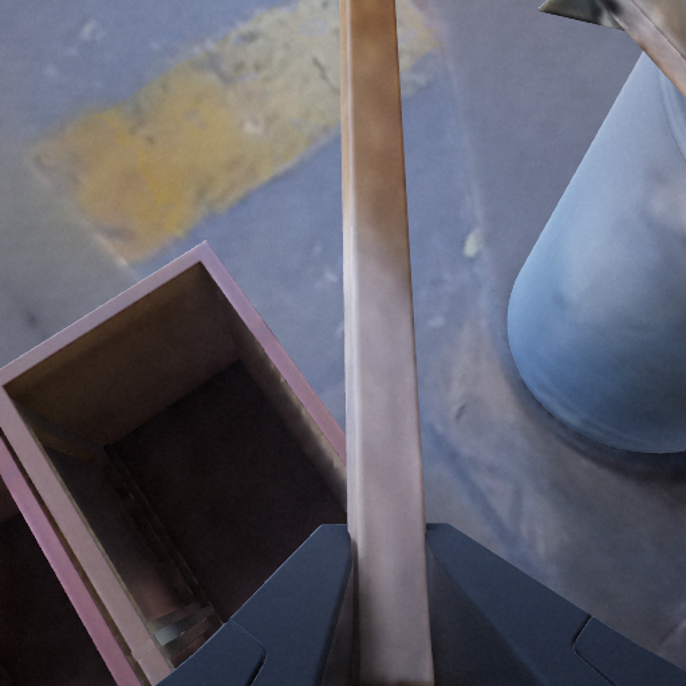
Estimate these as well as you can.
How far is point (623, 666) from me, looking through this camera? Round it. approximately 0.07 m
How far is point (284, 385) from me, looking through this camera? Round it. approximately 0.37 m
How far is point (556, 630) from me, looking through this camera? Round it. approximately 0.07 m
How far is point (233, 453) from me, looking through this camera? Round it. approximately 0.52 m
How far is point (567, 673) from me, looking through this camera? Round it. approximately 0.06 m
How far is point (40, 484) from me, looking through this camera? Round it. approximately 0.32 m
